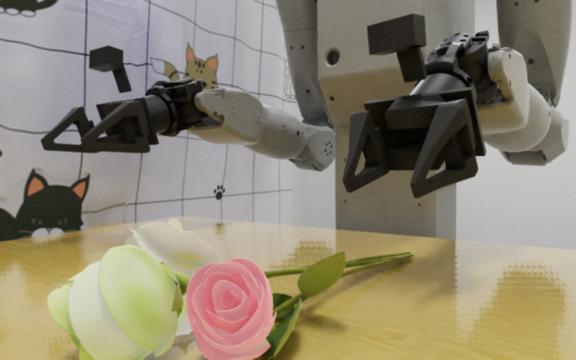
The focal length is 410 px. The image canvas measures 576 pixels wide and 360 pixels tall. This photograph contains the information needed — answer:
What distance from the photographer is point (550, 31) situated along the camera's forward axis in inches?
27.21

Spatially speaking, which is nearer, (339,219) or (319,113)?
(339,219)

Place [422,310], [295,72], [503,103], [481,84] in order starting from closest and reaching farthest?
[422,310] → [481,84] → [503,103] → [295,72]

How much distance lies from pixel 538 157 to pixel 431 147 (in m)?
0.559

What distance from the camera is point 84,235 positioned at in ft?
2.090

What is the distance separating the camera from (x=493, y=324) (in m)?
0.269

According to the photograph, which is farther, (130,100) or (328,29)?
(328,29)

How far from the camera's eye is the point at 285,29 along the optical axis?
3.048 ft

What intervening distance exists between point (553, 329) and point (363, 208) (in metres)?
0.481

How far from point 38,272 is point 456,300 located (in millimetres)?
393

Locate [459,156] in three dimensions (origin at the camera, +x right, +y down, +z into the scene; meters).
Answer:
(0.143, -0.020, 0.343)

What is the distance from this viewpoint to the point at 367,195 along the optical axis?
2.400ft

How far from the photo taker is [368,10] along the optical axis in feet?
2.151

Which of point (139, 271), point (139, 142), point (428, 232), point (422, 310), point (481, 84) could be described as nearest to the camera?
point (139, 271)

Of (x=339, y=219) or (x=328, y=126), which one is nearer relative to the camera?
(x=339, y=219)

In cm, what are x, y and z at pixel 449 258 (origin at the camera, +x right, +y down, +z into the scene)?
(18.0, 8.7, 46.0)

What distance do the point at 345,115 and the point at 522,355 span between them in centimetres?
55.4

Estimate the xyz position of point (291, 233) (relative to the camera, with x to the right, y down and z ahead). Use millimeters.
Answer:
(5, 83, 639)

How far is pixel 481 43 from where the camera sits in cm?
43.5

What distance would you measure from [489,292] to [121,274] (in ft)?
0.928

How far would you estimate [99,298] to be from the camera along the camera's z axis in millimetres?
194

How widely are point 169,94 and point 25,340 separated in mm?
457

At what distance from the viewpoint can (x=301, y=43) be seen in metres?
0.916
